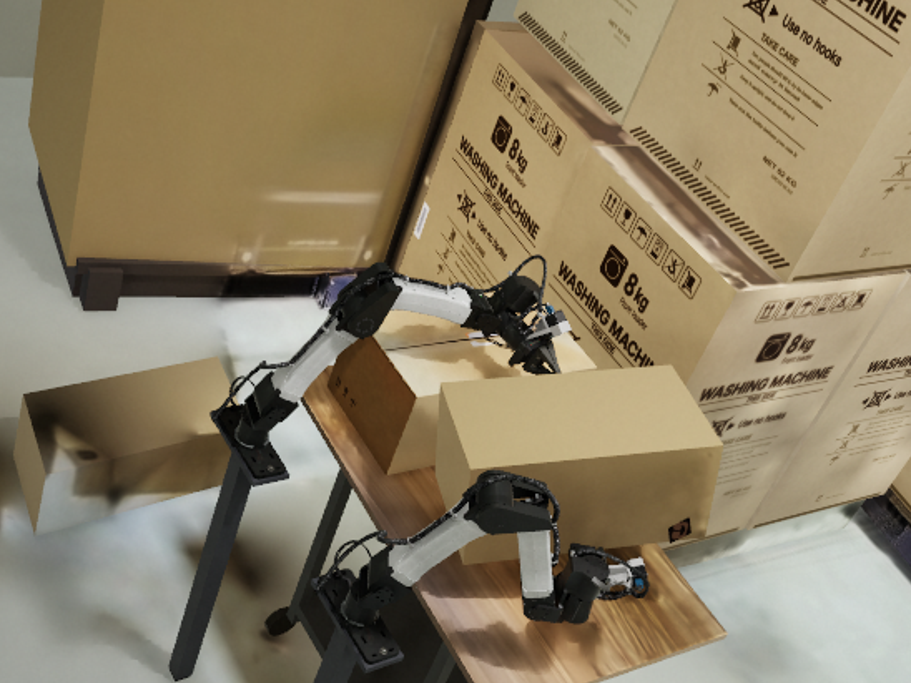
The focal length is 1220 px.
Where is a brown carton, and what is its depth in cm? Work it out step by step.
Position in the image: (80, 441)
Edge pixels: (110, 377), (144, 506)
Size in pixels = sqrt((144 - 110)^2 + (506 - 377)^2) = 133 px
Real size ≈ 35.5 cm
Distance = focal length * real size / size in pixels = 1220 * 35.5 / 133 = 325.6 cm
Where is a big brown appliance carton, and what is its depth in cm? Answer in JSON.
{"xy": [459, 235], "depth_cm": 376.8}
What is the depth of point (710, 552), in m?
3.783
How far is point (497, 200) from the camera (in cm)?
358.9
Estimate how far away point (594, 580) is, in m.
2.134
